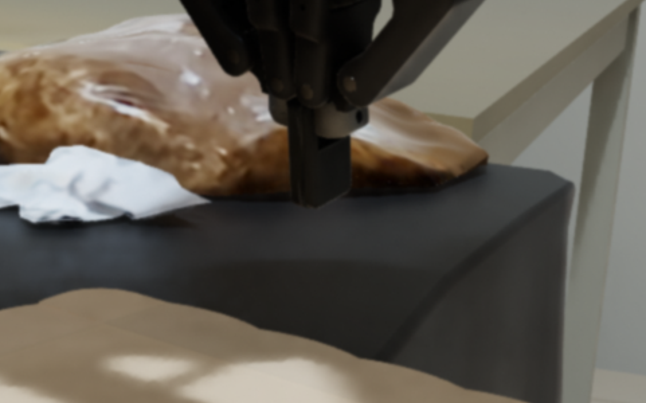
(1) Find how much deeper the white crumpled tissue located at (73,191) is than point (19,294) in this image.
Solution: That's about 12.0 centimeters.
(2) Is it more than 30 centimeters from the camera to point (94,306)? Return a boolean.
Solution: True
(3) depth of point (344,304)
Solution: Roughly 65.4 centimeters from the viewpoint.
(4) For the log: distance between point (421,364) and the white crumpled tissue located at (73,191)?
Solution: Around 19.4 centimeters, point to point.
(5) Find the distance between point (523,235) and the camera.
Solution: 82.1 centimeters or so.
